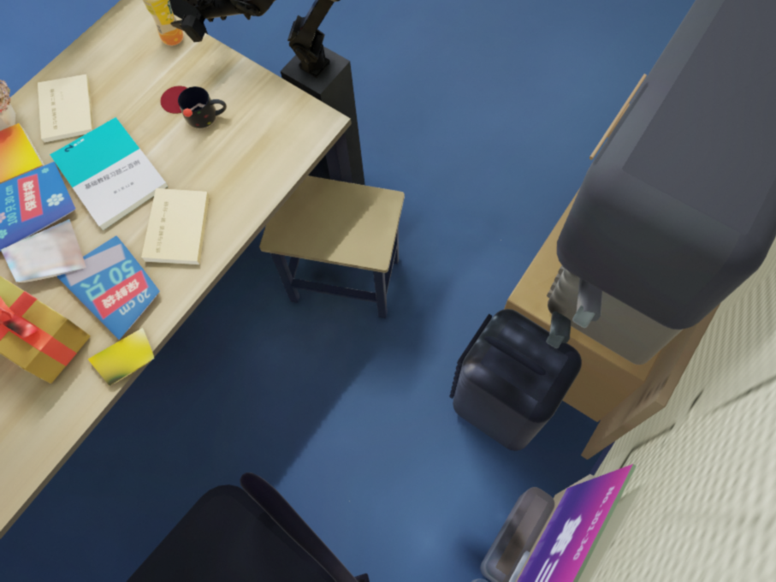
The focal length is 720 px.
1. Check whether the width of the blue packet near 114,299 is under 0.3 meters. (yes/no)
Yes.
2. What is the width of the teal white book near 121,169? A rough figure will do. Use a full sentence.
From the image, the width of the teal white book near 121,169 is estimated at 0.2 meters.
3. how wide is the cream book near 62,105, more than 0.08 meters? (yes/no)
Yes.
